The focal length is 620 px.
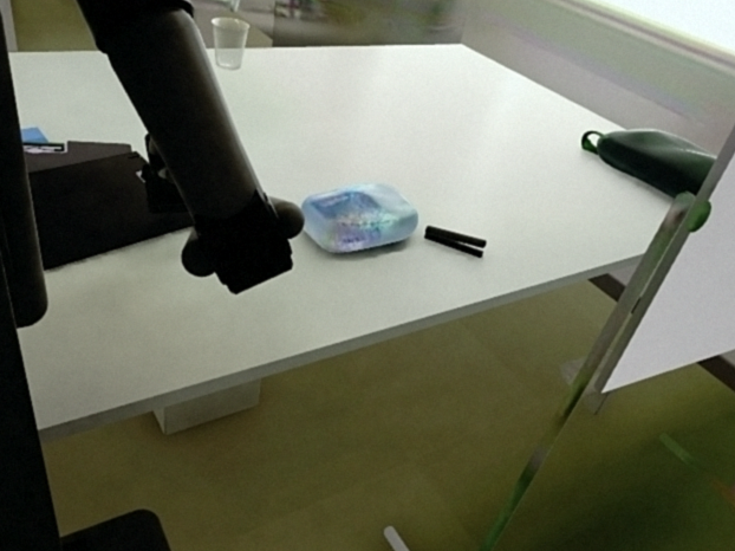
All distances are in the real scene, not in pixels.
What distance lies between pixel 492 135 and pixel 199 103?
1.187 m

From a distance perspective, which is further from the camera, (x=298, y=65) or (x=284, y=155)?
(x=298, y=65)

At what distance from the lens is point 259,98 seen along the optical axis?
1.502 metres

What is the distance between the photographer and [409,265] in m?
1.043

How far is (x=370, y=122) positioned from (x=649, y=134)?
0.688 m

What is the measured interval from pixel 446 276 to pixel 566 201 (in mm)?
461

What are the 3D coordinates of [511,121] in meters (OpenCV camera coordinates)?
(0.384, -0.412, 1.692)

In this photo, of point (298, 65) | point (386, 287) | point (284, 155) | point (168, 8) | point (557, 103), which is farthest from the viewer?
point (557, 103)

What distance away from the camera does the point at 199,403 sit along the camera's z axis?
1.537 m

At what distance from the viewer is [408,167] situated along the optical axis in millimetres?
1347

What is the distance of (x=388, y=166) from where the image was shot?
1333 mm

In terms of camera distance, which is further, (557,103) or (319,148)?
(557,103)

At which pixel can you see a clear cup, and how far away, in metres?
(234,30), 1.546 metres

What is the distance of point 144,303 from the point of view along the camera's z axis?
84.5 cm

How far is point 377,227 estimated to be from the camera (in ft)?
3.383

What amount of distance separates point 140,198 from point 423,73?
3.684 feet

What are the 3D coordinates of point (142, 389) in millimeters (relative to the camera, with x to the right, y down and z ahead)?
(-267, 135, 724)

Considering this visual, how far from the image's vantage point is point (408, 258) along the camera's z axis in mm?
1060
